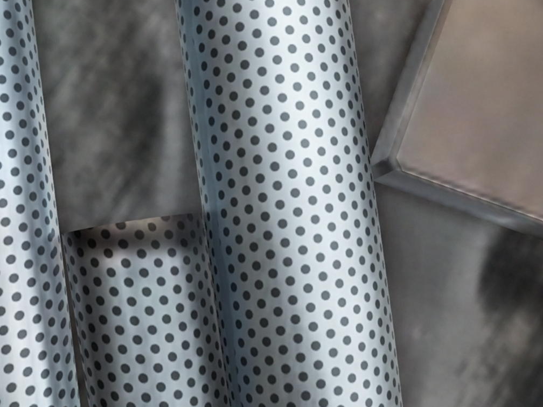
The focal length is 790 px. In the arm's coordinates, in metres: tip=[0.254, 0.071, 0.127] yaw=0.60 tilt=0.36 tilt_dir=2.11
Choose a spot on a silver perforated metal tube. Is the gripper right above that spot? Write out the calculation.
Silver perforated metal tube: pixel (304, 58)
Spot straight below the gripper: (270, 317)
Offset right in the image ~ 0.009 m
Offset up in the image ~ 0.069 m
Image right, in the arm's axes = (cos(yaw), sin(yaw)) = (cos(0.60), sin(0.60)) = (0.825, 0.565)
Image up, in the arm's axes = (-sin(yaw), cos(yaw)) = (-0.565, 0.825)
Move = offset right * image right + offset up * image up = 0.009 * (0.825, 0.565) + 0.069 * (-0.565, 0.825) = (-0.032, 0.062) m
Target = tip + move = (0.254, 0.071) + (-0.032, 0.062) = (0.222, 0.133) m
Distance to move = sqrt((-0.032)**2 + 0.062**2) = 0.070 m
Lined up (within 0.02 m)? 0.070 >= 0.02, so no
